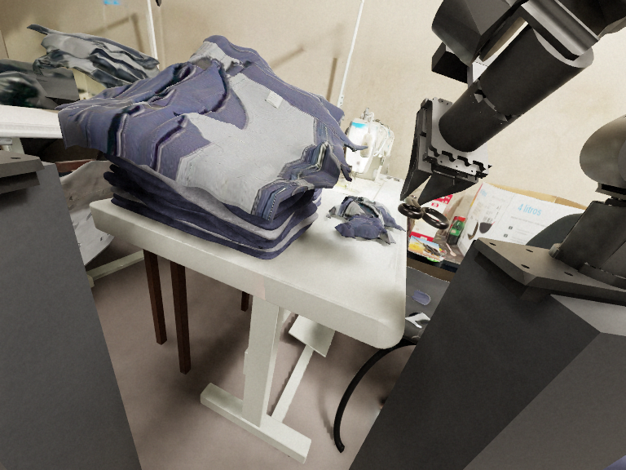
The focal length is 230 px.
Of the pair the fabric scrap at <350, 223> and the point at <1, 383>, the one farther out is the fabric scrap at <350, 223>.
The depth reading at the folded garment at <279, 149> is 36 cm.
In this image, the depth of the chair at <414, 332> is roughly 69 cm.
